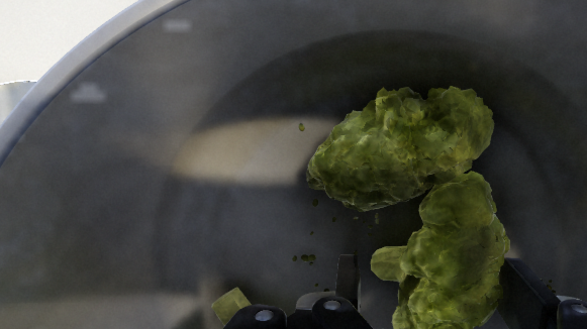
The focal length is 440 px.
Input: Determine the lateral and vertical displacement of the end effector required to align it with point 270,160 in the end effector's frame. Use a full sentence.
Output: To face point 270,160 head-on, the hand should translate 2.5 inches to the left and 1.7 inches up.
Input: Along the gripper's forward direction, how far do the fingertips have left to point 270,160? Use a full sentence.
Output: To be level with point 270,160, the gripper must still advance 0.8 inches.
